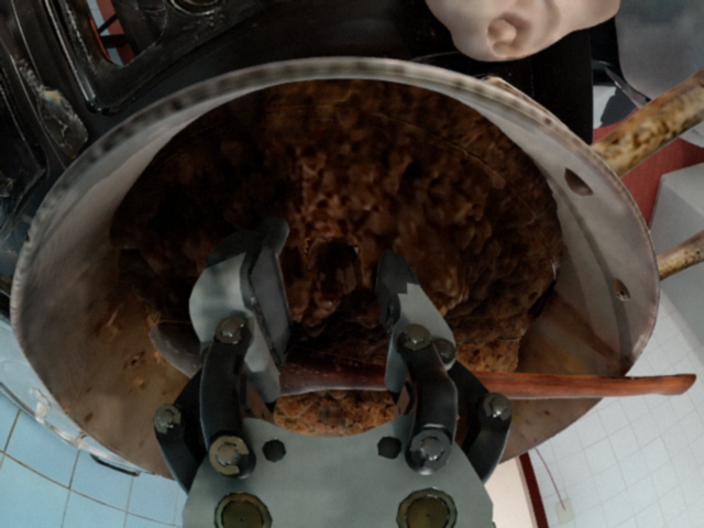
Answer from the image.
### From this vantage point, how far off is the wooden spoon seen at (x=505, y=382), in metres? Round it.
I'd estimate 0.13 m.

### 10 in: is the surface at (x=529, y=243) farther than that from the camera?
No.

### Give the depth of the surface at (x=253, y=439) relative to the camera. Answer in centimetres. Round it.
About 6 cm from the camera.

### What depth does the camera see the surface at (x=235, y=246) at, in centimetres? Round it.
9 cm.

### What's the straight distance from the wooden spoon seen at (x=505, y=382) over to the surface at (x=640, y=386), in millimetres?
roughly 93 mm

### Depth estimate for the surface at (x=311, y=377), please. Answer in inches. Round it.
Around 6 in.

